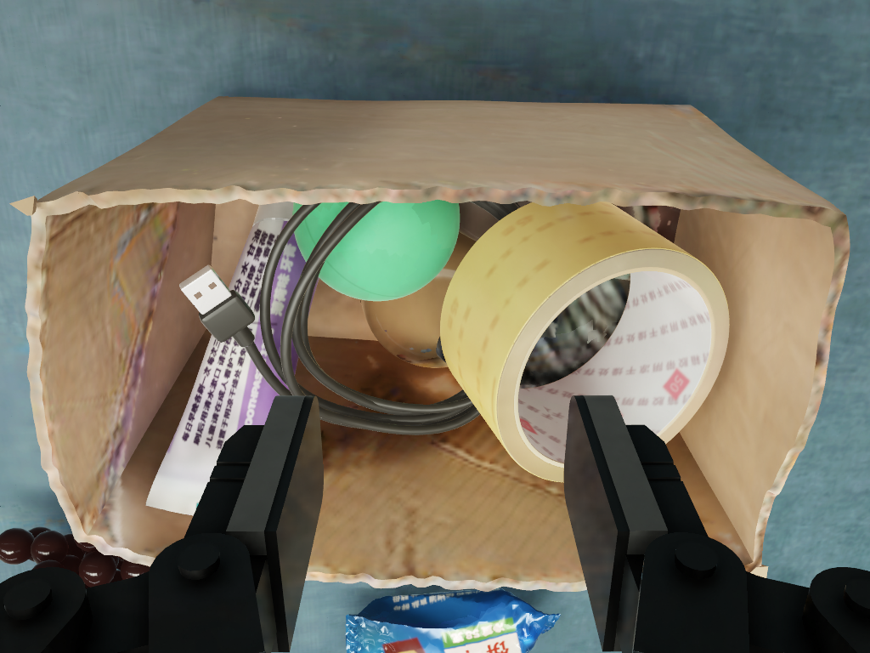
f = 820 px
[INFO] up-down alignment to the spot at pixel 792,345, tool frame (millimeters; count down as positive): 38
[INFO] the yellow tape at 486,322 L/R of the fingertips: right
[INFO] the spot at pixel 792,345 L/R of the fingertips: right
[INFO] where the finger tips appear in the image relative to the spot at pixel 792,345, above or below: below
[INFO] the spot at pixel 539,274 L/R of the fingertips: right
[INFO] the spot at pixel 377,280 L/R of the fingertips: left
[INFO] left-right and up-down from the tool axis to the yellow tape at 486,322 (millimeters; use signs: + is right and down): 16, 38
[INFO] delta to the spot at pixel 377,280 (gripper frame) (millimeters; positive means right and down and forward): -23, 38, 164
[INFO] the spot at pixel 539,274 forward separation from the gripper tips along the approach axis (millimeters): 125
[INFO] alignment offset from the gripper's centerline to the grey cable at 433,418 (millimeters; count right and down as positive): -2, 99
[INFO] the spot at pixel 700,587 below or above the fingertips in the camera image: below
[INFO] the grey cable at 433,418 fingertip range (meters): 0.191
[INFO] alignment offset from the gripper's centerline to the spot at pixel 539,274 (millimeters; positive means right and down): 32, 19
